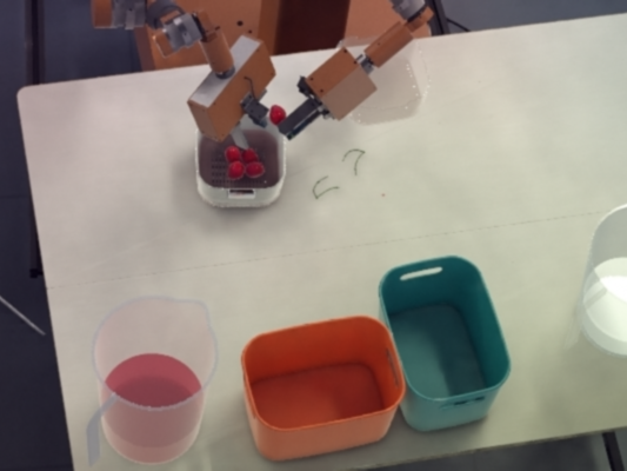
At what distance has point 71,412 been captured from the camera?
436.9cm

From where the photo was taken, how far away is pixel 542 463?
5.245 m

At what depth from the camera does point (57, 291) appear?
175.98 inches

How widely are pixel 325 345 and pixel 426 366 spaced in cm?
18.9

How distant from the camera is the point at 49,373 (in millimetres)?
5253

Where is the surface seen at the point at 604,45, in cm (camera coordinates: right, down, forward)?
(52.0, -34.0, 478.4)

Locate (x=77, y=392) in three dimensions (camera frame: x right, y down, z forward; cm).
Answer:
(-38.9, 25.8, 438.6)

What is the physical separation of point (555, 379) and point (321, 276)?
1.415ft

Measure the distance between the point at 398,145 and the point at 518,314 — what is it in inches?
14.89

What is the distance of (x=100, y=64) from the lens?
18.356ft

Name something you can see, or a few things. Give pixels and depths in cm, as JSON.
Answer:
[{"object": "translucent basin", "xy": [215, 160], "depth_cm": 457.6}, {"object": "teal basket", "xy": [444, 379], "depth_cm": 444.7}, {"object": "orange basket", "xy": [284, 375], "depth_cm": 442.8}]

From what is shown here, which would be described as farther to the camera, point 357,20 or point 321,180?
point 357,20

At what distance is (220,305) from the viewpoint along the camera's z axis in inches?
176.43

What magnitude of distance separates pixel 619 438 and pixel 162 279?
121.0 centimetres

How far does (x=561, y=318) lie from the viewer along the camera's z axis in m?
4.520

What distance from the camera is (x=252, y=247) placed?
4.537 meters

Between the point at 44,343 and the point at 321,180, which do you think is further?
the point at 44,343

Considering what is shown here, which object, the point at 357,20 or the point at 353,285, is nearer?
the point at 353,285
